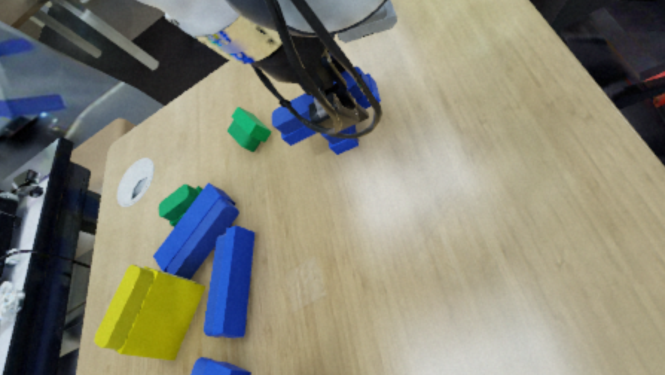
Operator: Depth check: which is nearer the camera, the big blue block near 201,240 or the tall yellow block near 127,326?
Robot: The tall yellow block is closer to the camera.
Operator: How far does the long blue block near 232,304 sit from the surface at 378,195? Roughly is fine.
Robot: Best guess: 21 cm.
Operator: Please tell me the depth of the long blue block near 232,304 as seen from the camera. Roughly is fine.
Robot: Depth: 50 cm.
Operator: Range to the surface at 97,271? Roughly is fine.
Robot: Around 72 cm.
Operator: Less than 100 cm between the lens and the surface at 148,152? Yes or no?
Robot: yes
